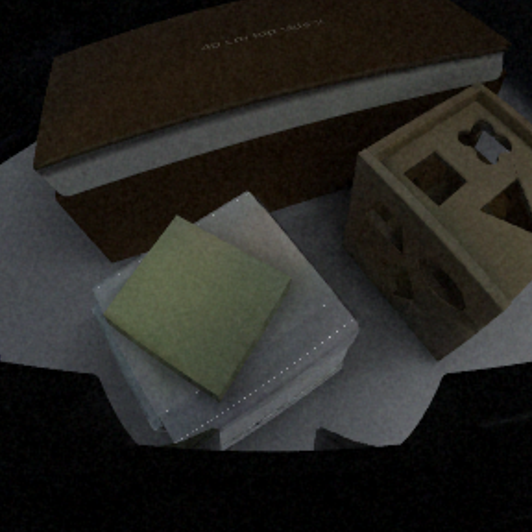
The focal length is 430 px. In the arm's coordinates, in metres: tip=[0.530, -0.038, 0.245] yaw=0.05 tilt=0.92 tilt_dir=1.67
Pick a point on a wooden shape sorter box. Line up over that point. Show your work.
Wooden shape sorter box: pixel (453, 303)
Going straight down, the gripper lands at: (281, 444)
Offset right in the picture: about 0.122 m
Offset up in the picture: about 0.085 m
Picture right, in the arm's axes = (cos(yaw), sin(yaw)) = (cos(0.05), sin(0.05)) = (0.999, 0.050)
Picture up, in the arm's axes = (-sin(yaw), cos(yaw)) = (-0.050, 0.999)
Move = offset right * picture right + offset up * picture up = 0.122 * (0.999, 0.050) + 0.085 * (-0.050, 0.999) = (0.118, 0.091) m
New position = tip + move = (0.530, -0.038) + (0.118, 0.091) = (0.648, 0.053) m
Length of the move = sqrt(0.118^2 + 0.091^2) = 0.149 m
Already lined up (within 0.02 m)? 0.149 >= 0.02, so no
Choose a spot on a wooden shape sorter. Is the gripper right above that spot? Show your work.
Wooden shape sorter: pixel (466, 220)
Going straight down, the gripper lands at: (281, 444)
Offset right in the picture: about 0.127 m
Offset up in the picture: about 0.128 m
Picture right, in the arm's axes = (cos(yaw), sin(yaw)) = (cos(0.05), sin(0.05)) = (0.999, 0.050)
Picture up, in the arm's axes = (-sin(yaw), cos(yaw)) = (-0.050, 0.999)
Move = offset right * picture right + offset up * picture up = 0.127 * (0.999, 0.050) + 0.128 * (-0.050, 0.999) = (0.120, 0.134) m
New position = tip + move = (0.530, -0.038) + (0.120, 0.134) = (0.650, 0.096) m
Length of the move = sqrt(0.120^2 + 0.134^2) = 0.180 m
Lined up (within 0.02 m)? 0.180 >= 0.02, so no
